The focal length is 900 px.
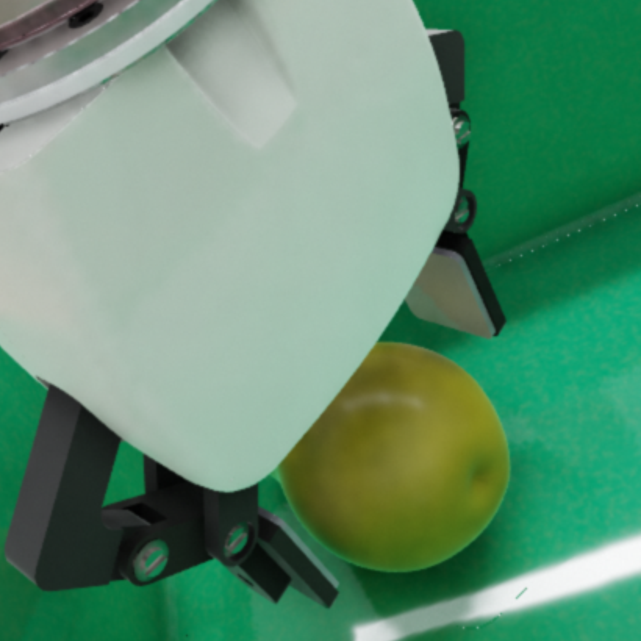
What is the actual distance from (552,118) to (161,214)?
208 millimetres

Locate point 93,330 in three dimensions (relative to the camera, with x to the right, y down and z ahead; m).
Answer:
(-0.037, 0.002, 0.147)

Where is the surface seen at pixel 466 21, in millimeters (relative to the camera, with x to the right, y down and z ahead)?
(48, -98, 292)

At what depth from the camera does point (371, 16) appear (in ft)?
0.570

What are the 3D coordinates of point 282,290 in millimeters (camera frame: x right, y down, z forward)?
(-7, -6, 173)

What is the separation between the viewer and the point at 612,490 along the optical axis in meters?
0.275

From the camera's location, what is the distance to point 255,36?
0.154 m

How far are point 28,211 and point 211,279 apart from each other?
37 millimetres

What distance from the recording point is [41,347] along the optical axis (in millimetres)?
158

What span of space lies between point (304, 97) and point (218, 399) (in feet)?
0.192

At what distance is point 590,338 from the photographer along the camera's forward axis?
311 millimetres

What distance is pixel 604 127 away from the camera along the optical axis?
1.055 ft

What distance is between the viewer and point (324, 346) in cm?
19.0

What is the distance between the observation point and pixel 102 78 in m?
0.131

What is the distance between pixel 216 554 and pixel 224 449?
0.125 ft

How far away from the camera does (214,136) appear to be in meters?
0.149

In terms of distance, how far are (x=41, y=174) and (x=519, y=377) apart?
0.216 meters
